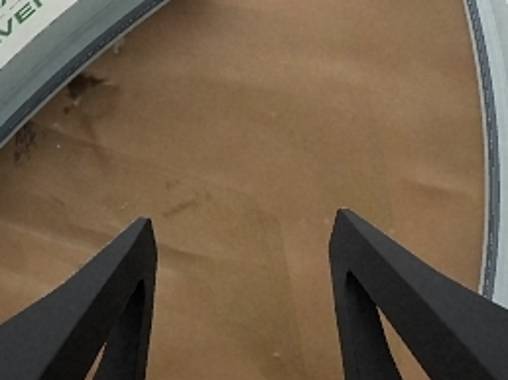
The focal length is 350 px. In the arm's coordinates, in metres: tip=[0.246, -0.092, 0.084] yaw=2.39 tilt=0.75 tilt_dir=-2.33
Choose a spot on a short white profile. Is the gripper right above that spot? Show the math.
Short white profile: at (26, 54)
Spot straight below the gripper: (233, 224)
Error right in the picture ≈ -0.137 m
Error up in the picture ≈ 0.104 m
Picture right, in the arm's axes = (cos(yaw), sin(yaw)) = (cos(2.39), sin(2.39)) = (-0.731, 0.683)
Picture up, in the arm's axes = (-sin(yaw), cos(yaw)) = (-0.683, -0.731)
Move = error right × picture right + error up × picture up = -0.137 × (-0.731, 0.683) + 0.104 × (-0.683, -0.731) = (0.029, -0.170) m
Goal = tip + move = (0.246, -0.092) + (0.029, -0.170) = (0.275, -0.262) m
Distance to move = √(0.029² + (-0.170)²) = 0.172 m
Lined up (within 0.02 m)? 0.172 ≥ 0.02, so no
